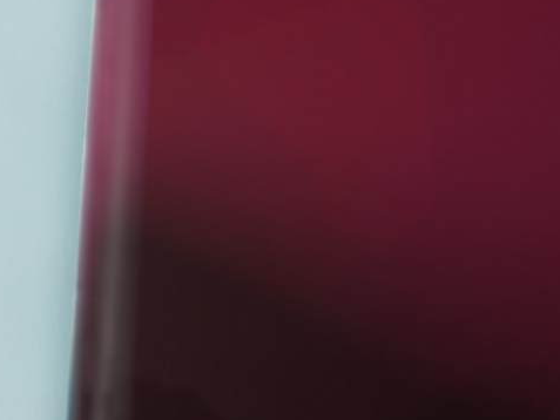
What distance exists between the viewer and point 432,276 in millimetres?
98

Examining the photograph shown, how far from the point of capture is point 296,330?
98 mm

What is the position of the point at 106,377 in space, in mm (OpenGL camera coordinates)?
(-12, -11, -98)

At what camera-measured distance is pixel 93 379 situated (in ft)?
0.32

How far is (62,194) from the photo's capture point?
0.12m

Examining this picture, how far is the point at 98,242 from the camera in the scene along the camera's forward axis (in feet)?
0.33

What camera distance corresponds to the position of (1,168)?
0.401 feet

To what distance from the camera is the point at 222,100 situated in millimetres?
103

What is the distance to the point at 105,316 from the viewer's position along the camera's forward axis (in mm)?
99

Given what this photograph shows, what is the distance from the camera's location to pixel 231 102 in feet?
0.34
